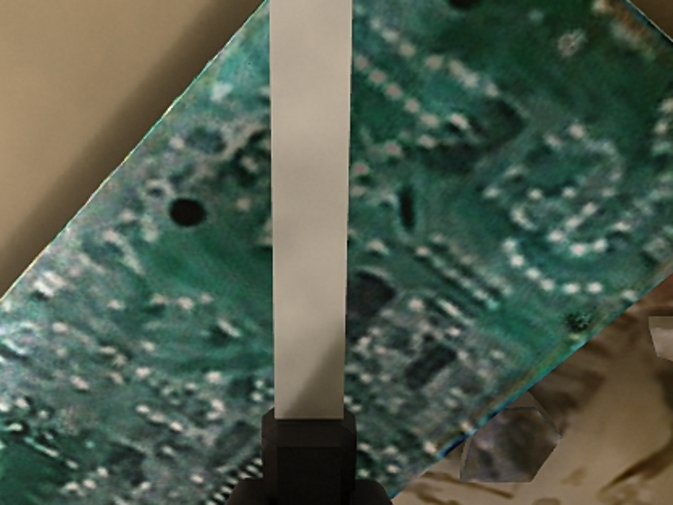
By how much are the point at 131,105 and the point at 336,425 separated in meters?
0.091

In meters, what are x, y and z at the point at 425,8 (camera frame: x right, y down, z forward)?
(0.011, -0.030, 0.156)

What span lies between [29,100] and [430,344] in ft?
0.238

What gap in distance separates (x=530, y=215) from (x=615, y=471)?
86 millimetres

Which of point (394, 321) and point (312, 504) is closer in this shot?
point (312, 504)

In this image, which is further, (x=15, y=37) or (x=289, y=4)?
(x=15, y=37)

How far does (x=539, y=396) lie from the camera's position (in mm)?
229

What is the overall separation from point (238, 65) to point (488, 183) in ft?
0.124

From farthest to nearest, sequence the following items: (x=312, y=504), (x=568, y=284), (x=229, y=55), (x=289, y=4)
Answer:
(x=568, y=284)
(x=229, y=55)
(x=312, y=504)
(x=289, y=4)

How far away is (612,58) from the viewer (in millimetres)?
161

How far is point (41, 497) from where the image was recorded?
0.661 ft

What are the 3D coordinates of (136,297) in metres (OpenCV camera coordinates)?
(-0.029, 0.007, 0.180)

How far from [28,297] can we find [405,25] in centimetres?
6.8

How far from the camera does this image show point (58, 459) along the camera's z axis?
197 mm

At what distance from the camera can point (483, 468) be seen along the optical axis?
23.1cm

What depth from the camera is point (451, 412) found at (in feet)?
0.634

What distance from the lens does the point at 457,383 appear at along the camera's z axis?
0.623 ft

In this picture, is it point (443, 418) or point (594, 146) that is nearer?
point (594, 146)

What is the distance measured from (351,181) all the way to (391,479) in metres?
0.056

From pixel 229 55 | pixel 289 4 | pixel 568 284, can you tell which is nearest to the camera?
pixel 289 4

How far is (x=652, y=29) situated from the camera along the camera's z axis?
158 mm

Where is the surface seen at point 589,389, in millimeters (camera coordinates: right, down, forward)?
(46, 25, 229)

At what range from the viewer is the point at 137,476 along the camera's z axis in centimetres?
19.9
